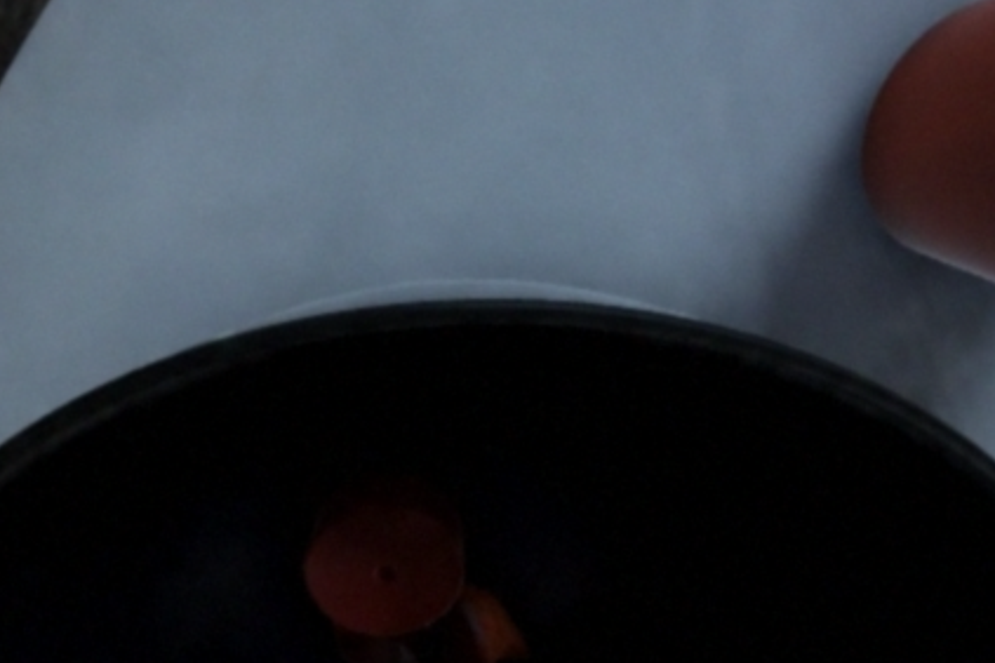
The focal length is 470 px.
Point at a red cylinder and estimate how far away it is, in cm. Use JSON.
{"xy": [368, 565], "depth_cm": 11.1}
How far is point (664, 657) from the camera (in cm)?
12.3
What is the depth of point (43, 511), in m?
0.071
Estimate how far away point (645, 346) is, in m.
0.088
